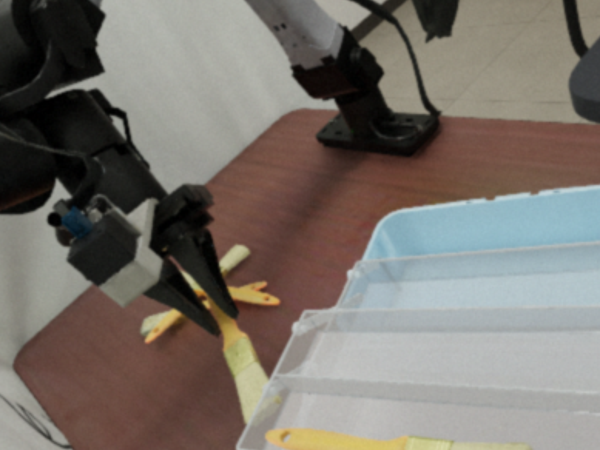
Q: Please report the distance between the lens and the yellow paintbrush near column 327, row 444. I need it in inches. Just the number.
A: 13.4
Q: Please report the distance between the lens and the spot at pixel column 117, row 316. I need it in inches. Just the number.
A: 31.6
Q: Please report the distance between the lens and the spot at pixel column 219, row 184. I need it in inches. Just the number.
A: 38.3
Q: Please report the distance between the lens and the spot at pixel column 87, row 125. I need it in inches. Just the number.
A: 17.3
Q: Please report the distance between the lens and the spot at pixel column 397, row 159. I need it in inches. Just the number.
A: 30.1
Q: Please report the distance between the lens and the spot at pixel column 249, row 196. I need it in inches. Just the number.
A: 35.0
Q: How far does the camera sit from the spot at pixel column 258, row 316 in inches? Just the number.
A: 25.7
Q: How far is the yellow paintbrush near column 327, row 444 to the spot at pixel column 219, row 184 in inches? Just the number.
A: 26.6
